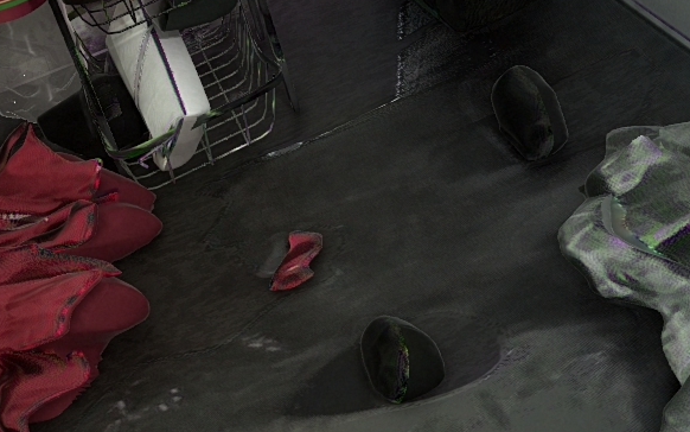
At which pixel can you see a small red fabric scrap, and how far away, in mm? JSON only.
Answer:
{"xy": [310, 247], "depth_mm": 966}

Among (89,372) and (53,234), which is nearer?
(89,372)

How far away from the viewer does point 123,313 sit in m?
0.89

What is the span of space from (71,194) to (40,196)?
0.095 feet

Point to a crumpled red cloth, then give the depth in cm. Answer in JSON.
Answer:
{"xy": [69, 288], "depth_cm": 86.6}

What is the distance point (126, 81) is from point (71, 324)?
30.3 centimetres

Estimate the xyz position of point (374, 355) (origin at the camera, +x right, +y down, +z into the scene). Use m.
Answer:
(0.021, 0.101, 0.840)

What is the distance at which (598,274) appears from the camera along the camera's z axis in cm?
83.7

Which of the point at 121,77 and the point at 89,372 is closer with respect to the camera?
the point at 89,372

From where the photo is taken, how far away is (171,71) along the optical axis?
1.02 m

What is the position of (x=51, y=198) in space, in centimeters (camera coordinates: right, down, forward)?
(-25.3, -1.5, 100.4)

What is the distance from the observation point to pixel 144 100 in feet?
3.43

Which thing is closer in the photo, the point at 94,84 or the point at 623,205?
the point at 623,205

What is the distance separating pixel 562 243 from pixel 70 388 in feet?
1.25

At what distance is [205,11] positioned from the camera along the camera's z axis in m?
1.02

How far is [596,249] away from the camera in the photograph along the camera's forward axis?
83.7 centimetres

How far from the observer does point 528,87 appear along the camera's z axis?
102.2 cm

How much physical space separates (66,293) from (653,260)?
0.43 metres

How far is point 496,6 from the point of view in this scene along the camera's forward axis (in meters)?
1.19
